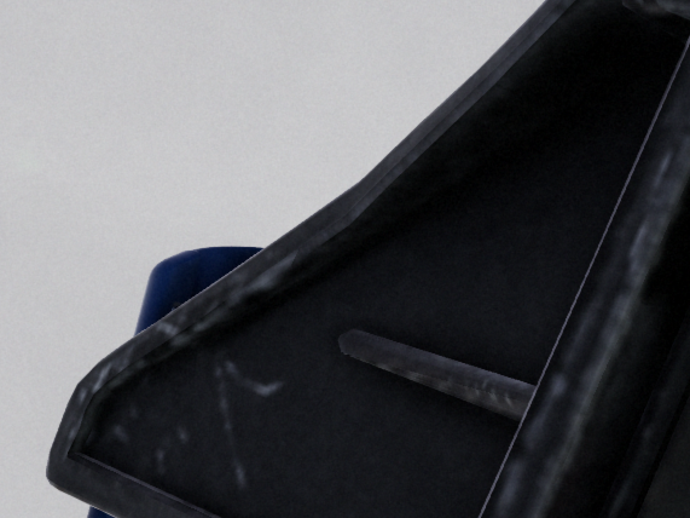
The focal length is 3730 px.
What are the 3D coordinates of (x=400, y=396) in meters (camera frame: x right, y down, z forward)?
(0.005, 0.012, 0.334)

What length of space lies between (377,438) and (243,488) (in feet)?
0.054

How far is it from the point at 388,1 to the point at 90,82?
0.171 ft

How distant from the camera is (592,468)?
0.972 ft

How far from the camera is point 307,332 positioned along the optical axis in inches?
13.58

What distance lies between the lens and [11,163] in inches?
24.52

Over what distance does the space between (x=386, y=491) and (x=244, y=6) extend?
30.7cm

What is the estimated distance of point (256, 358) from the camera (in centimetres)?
34.8

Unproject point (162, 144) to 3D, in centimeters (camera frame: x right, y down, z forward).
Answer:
(-3.1, -1.9, 62.5)

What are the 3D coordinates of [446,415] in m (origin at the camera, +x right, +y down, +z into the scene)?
(0.009, 0.014, 0.329)

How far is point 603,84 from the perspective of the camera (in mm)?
329

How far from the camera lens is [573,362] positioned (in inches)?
11.65

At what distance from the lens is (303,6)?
63.1 cm

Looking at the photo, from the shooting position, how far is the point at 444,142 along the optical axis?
1.088 ft

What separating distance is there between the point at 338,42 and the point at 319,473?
0.976ft

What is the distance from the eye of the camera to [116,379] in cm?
35.9
